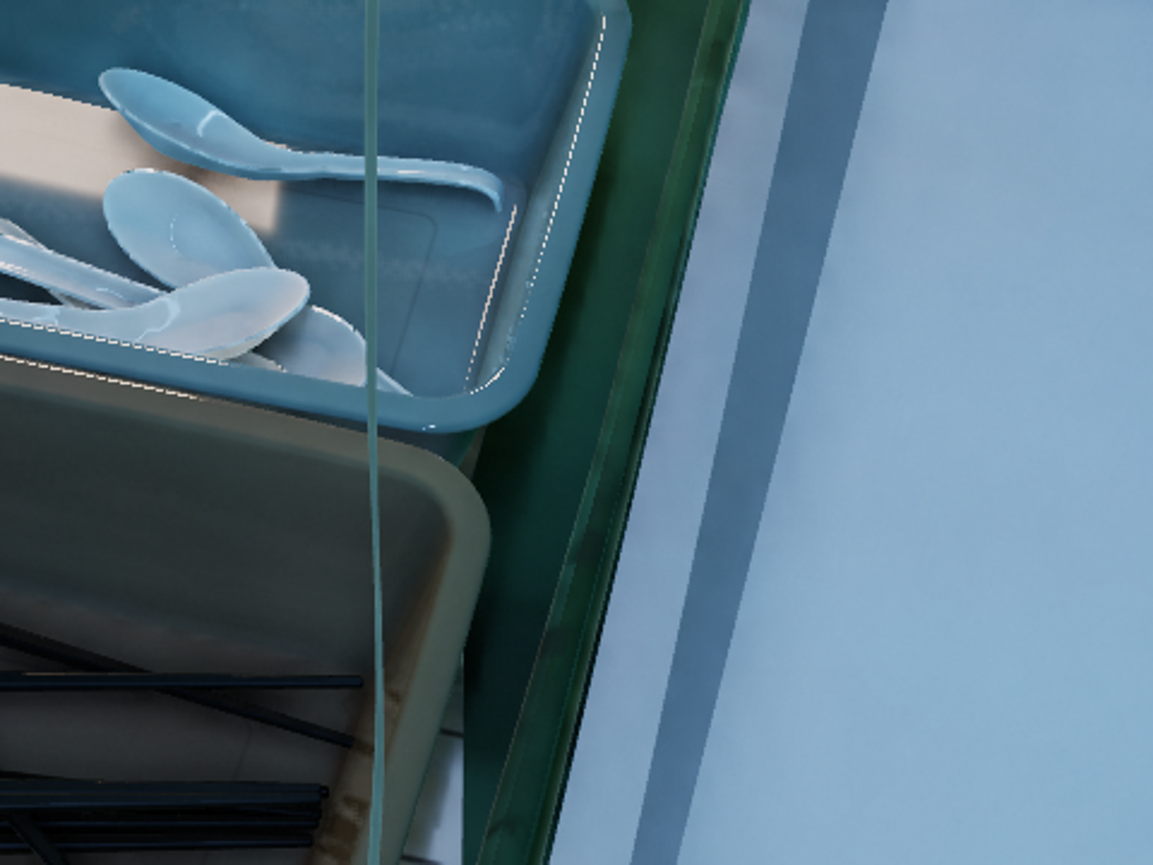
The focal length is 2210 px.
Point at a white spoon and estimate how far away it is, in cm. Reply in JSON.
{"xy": [169, 210], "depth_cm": 84.7}
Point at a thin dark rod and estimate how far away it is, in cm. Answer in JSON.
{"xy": [183, 820], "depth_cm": 70.7}
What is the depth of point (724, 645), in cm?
49.6
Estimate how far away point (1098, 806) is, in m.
0.759
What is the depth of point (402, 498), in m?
0.703
